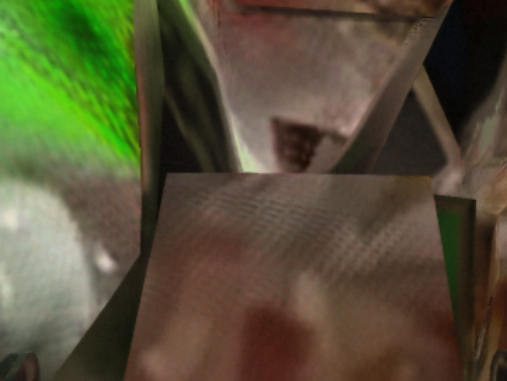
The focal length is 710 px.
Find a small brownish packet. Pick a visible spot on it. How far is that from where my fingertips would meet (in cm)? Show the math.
Where the fingertips would meet: at (265, 354), depth ≈ 9.6 cm
Small brownish packet: at (291, 329), depth ≈ 10.1 cm
Ahead = object depth − fingertip depth = 10.1 − 9.6 = 0.5 cm
Right of the fingertips ≈ 0.4 cm
Down from the fingertips ≈ -0.3 cm
Total distance = √(ahead² + right² + down²) = √(0.5² + 0.4² + (-0.3)²) = 0.7 cm
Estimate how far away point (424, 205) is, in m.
0.119
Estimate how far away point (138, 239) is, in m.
0.109
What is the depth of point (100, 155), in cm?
10.3
